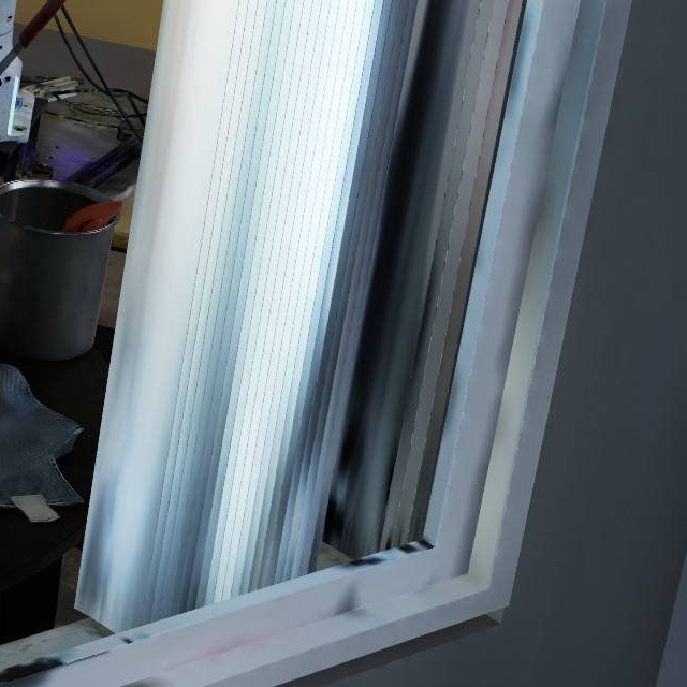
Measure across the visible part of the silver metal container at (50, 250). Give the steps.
Physical size ~ 20.8 cm
Endpoints: (44, 360), (55, 179)
Apparent size = sqrt((55 - 44)**2 + (360 - 179)**2) = 181 px
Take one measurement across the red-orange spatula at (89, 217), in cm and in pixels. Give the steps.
Physical size ~ 6.1 cm
Endpoints: (65, 224), (119, 210)
Apparent size = sqrt((119 - 65)**2 + (224 - 210)**2) = 56 px
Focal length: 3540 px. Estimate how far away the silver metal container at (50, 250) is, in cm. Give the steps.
Depth = focal length * physical size / apparent size = 3540 * 20.8 / 181 = 406.8 cm
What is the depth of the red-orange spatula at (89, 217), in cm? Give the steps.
Depth = focal length * physical size / apparent size = 3540 * 6.1 / 56 = 385.6 cm
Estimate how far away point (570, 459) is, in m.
3.23
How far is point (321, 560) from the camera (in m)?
3.28
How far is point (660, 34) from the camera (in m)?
3.05
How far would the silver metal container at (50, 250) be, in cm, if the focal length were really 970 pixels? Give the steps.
Depth = focal length * physical size / apparent size = 970 * 20.8 / 181 = 111.5 cm
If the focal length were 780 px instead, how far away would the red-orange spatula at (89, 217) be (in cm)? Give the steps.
Depth = focal length * physical size / apparent size = 780 * 6.1 / 56 = 85.0 cm
